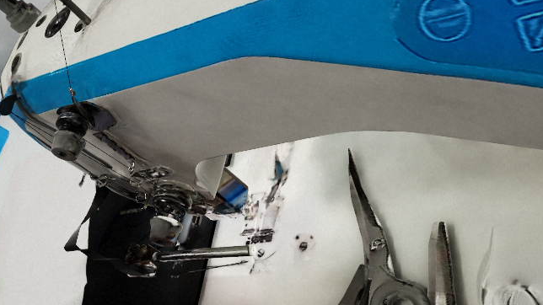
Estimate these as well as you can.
Q: So how far is the large grey scissors @ [379, 263] from the spot at pixel [443, 230] in meters? Reply in plain English.
A: The direct distance between the large grey scissors @ [379, 263] and the spot at pixel [443, 230] works out to 0.045 metres.
Q: Roughly how much farther back than the spot at pixel [424, 302] is the spot at pixel [164, 301] in meters? Reply in plain English.
A: Relative to the spot at pixel [424, 302], the spot at pixel [164, 301] is further back by 0.121 metres.
Q: Estimate the distance between the camera and the large grey scissors @ [379, 263]. In meters, please. Reply in plain English.
A: The camera depth at the large grey scissors @ [379, 263] is 0.333 metres.
